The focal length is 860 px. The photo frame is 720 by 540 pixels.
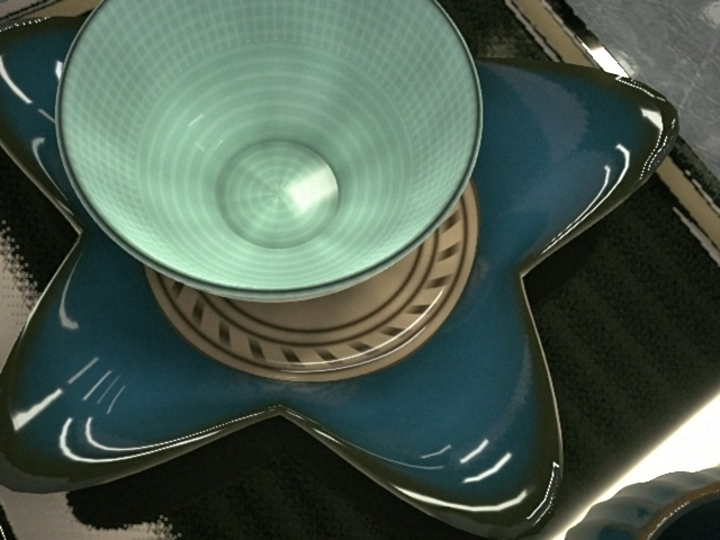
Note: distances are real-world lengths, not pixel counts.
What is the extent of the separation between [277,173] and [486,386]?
0.099m

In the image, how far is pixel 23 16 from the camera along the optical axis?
304 mm

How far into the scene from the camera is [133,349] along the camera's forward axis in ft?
0.804

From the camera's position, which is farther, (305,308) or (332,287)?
(305,308)

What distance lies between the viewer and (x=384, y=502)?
0.828 ft

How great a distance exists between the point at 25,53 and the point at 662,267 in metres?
0.215

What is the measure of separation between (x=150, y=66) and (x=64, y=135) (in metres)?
0.047

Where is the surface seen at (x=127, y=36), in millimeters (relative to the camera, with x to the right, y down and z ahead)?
(-66, -66, 244)

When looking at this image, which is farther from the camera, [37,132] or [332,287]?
[37,132]

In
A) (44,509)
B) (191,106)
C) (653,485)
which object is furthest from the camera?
(191,106)

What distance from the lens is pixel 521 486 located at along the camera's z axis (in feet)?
0.712

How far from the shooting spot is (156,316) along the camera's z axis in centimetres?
25.7

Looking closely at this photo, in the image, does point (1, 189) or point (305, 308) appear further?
point (1, 189)

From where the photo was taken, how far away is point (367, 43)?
0.866 feet

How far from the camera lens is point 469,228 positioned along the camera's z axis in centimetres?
27.6

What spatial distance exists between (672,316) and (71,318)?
0.185 meters

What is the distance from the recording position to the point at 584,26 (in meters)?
0.310

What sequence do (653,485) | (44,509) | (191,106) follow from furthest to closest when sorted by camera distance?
(191,106) > (44,509) > (653,485)

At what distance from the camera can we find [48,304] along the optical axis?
235 mm

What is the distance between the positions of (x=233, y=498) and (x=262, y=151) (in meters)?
0.111

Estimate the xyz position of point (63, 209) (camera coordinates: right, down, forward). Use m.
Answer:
(-0.086, -0.017, 0.250)

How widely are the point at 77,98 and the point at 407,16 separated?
0.312 ft

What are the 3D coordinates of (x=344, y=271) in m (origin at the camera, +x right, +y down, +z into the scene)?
(-0.004, 0.000, 0.244)
